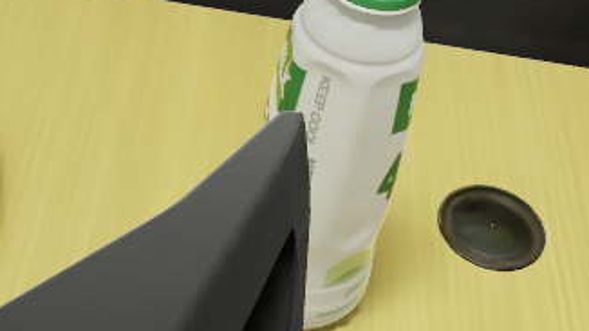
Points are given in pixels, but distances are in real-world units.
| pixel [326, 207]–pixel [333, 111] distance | 0.049 m. |
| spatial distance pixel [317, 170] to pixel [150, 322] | 0.378 m. |
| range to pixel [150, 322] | 0.078 m. |
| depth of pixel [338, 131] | 0.439 m. |
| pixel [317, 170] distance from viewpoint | 0.456 m. |
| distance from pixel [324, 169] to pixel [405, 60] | 0.057 m. |
